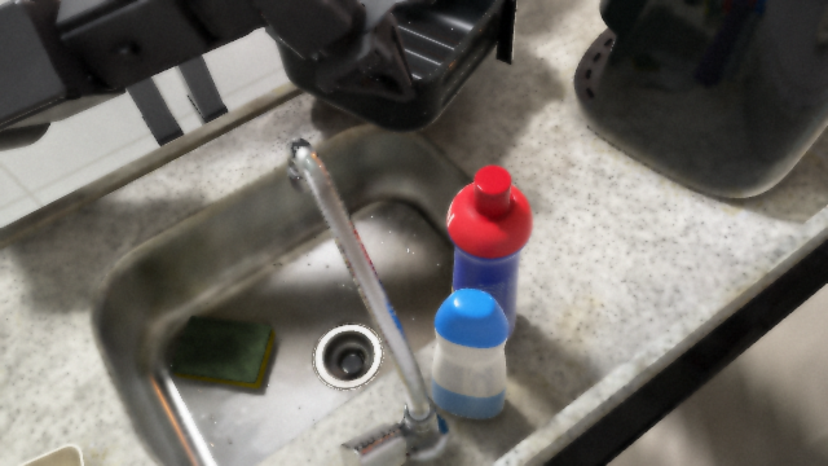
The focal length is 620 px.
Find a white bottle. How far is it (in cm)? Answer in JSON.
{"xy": [463, 377], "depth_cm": 48.7}
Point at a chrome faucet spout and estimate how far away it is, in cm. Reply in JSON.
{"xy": [393, 335], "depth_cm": 42.7}
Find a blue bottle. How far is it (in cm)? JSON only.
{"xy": [487, 260], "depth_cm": 46.0}
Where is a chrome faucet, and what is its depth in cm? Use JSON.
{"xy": [426, 444], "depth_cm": 54.6}
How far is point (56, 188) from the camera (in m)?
1.801
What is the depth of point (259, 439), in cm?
71.8
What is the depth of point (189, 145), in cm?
76.7
